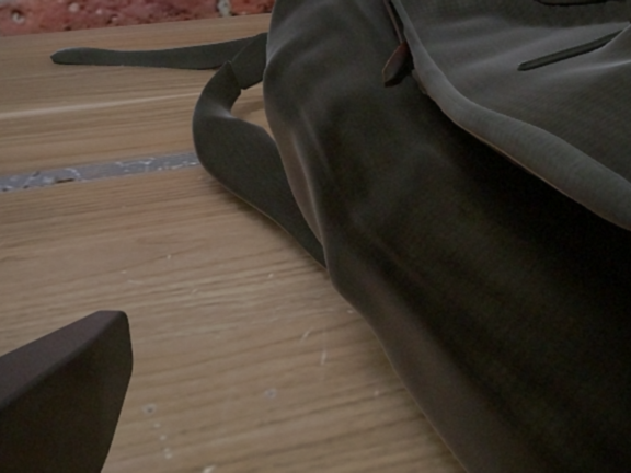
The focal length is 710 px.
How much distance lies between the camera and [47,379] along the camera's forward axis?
83mm

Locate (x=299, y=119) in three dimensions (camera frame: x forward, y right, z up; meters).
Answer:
(0.255, -0.006, 0.042)

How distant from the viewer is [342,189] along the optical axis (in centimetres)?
22.0

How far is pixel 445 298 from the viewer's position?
0.177 m

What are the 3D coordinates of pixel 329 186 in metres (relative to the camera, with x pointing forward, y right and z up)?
(0.226, 0.004, 0.016)

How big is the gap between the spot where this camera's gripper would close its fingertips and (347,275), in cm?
11.8

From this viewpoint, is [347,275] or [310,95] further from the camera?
[310,95]

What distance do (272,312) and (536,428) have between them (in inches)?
6.61

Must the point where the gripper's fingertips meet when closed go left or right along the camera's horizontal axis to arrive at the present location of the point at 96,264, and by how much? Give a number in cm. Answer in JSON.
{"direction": "left", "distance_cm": 11.9}

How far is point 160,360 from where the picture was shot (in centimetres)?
28.7

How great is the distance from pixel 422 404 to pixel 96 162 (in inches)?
10.91

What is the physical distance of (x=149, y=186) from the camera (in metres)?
0.402

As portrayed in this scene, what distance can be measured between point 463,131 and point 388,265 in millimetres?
44

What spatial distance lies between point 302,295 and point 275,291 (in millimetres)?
13

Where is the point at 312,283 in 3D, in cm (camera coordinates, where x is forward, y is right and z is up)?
(32.6, -0.1, -2.1)

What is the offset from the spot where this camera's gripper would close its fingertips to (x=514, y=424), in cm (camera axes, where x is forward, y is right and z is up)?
(5.4, 3.1, -2.6)

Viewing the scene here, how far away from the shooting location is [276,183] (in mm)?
355

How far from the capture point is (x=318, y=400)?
26.8cm

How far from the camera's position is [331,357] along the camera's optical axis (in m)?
0.287

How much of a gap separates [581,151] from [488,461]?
0.326ft

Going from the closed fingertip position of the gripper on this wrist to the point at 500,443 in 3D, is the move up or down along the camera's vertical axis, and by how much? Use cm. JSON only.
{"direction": "down", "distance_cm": 3.4}

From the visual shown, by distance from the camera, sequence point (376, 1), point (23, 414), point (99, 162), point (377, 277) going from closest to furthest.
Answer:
1. point (23, 414)
2. point (377, 277)
3. point (376, 1)
4. point (99, 162)

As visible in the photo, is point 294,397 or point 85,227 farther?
point 85,227

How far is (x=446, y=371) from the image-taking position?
0.186 m

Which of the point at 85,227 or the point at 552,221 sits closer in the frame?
the point at 552,221

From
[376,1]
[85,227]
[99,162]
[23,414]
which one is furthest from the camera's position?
[99,162]
